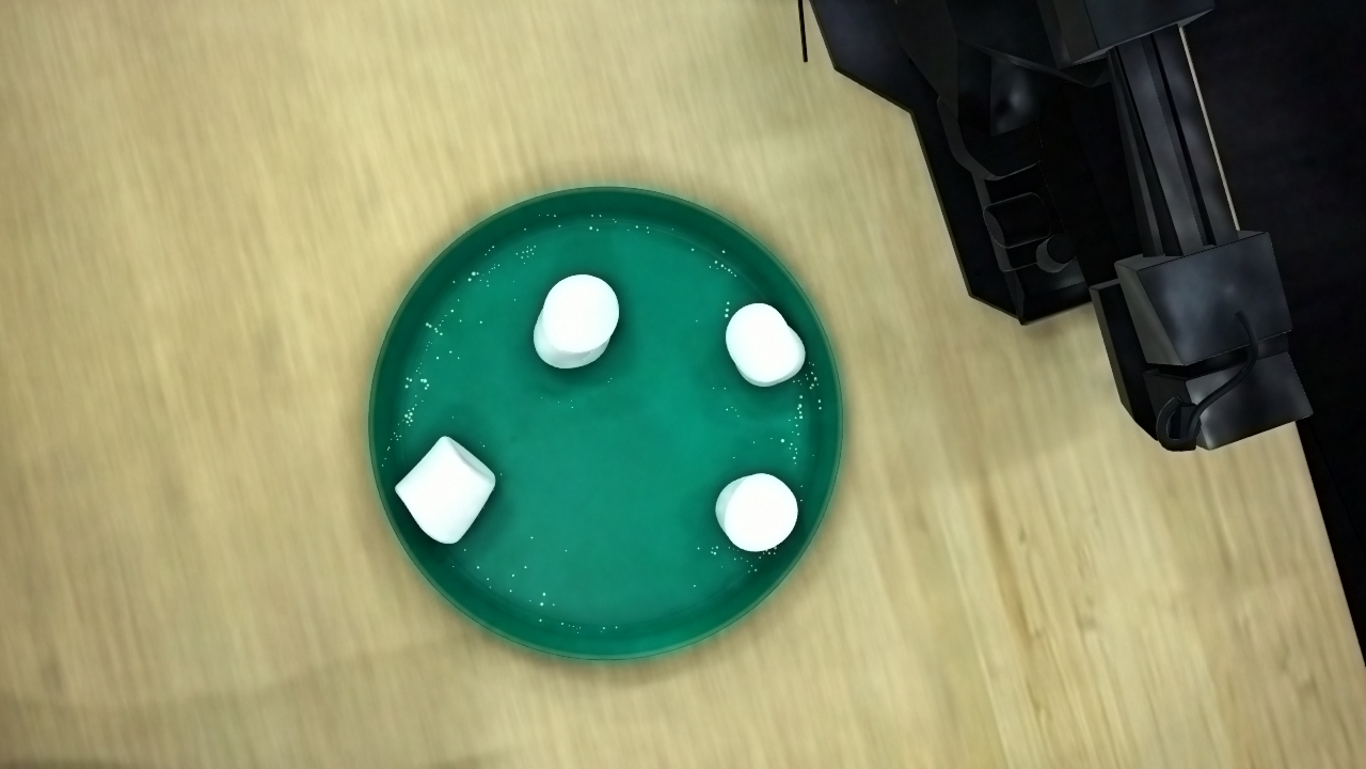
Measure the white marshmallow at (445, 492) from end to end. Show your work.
Physical size ~ 3.6 cm
Opposite edges: (417, 523), (477, 459)
Apparent size = sqrt((477 - 417)**2 + (523 - 459)**2) = 88 px
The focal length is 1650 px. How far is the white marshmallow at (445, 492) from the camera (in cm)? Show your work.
Depth = focal length * physical size / apparent size = 1650 * 3.6 / 88 = 67.5 cm
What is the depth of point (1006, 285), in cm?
67.0
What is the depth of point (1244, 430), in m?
0.562
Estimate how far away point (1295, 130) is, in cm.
146.8
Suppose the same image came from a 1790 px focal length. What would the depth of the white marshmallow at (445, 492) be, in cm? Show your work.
Depth = focal length * physical size / apparent size = 1790 * 3.6 / 88 = 73.2 cm
